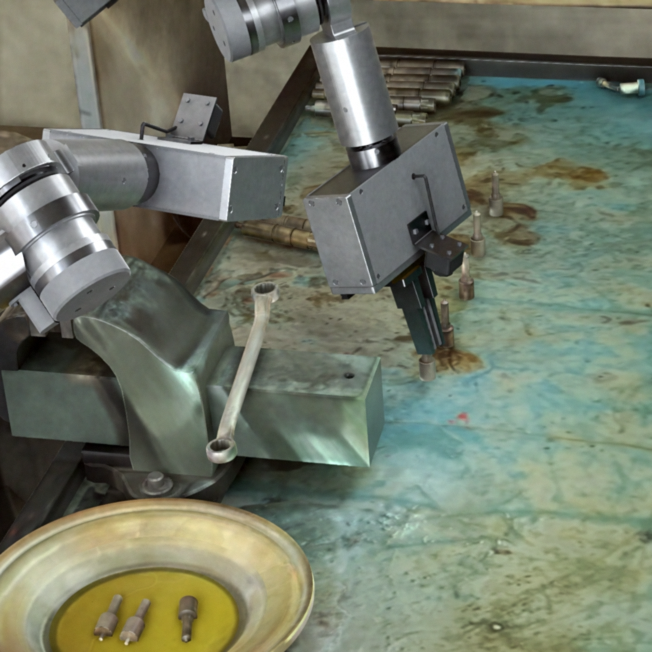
the surface at (37, 384)-the stepped metal cylinder located at (476, 250) closer to camera ... surface at (37, 384)
the long silver ring wrench located at (259, 324) camera depth (feet) ... 5.7
the surface at (509, 557) z distance from camera (feet) ... 5.4
depth gap the injector located at (261, 228) vs the surface at (97, 648) (feet) ... 1.7
